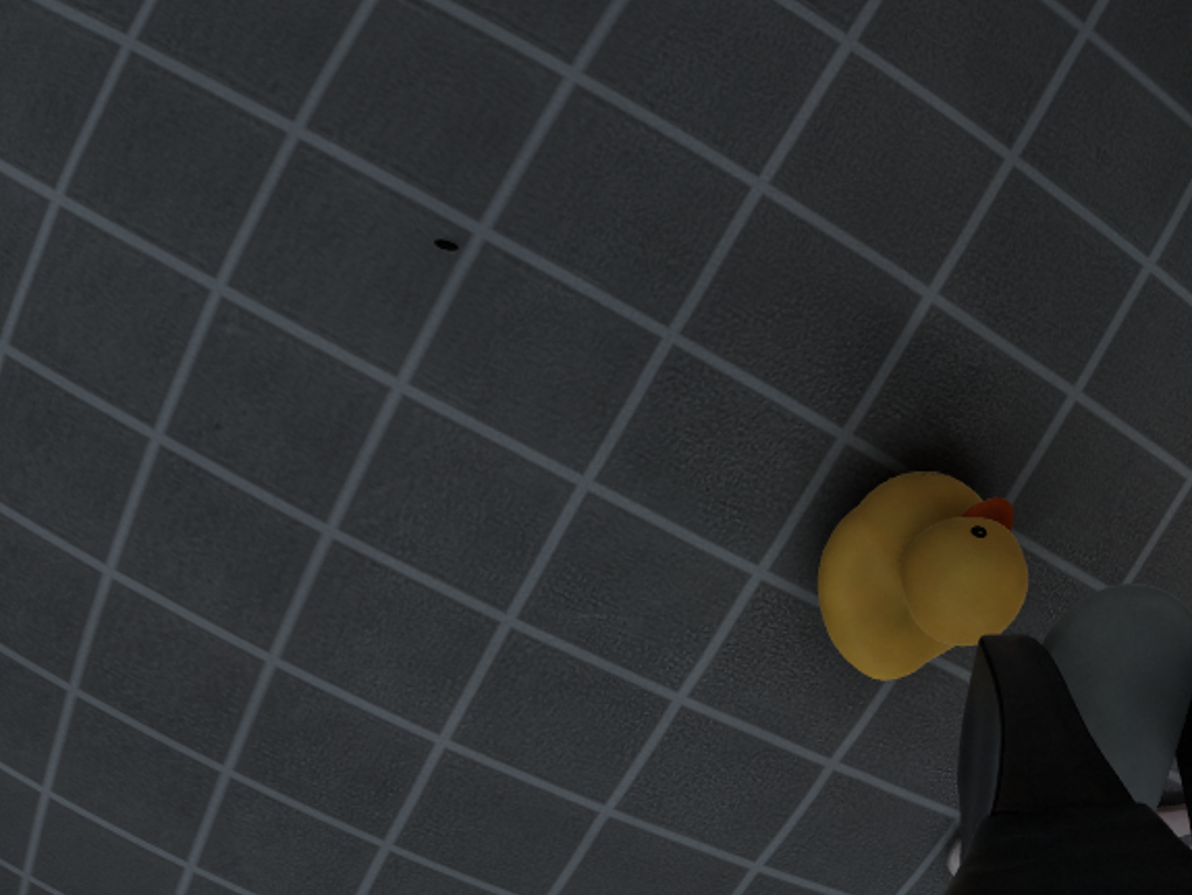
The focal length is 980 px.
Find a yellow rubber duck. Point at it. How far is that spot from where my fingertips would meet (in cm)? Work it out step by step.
Where the fingertips would meet: pixel (1103, 692), depth ≈ 11.8 cm
Yellow rubber duck: pixel (937, 580), depth ≈ 19.9 cm
Ahead = object depth - fingertip depth = 19.9 - 11.8 = 8.1 cm
Right of the fingertips ≈ -0.4 cm
Down from the fingertips ≈ -0.6 cm
Straight-line distance = √(ahead² + right² + down²) = √(8.1² + (-0.4)² + (-0.6)²) = 8.1 cm
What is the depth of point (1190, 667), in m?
0.111
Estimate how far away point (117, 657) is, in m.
0.214
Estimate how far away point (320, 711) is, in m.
0.227
